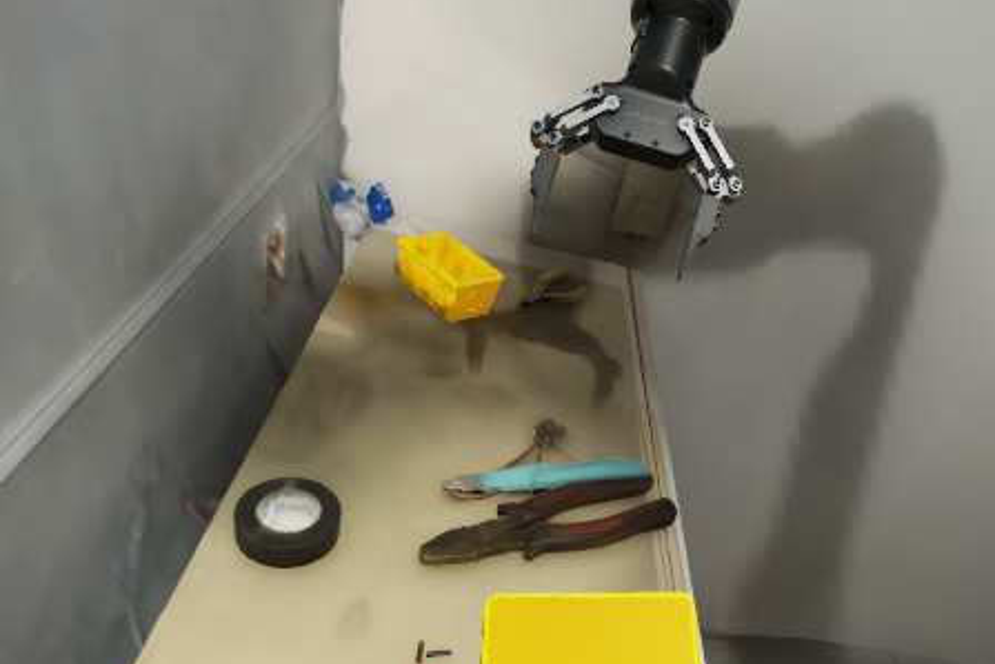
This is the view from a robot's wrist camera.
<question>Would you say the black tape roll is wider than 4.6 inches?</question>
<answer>no</answer>
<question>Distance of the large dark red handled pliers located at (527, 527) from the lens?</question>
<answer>22.1 inches</answer>
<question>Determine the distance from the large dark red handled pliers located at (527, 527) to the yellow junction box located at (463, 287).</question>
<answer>11.7 inches</answer>
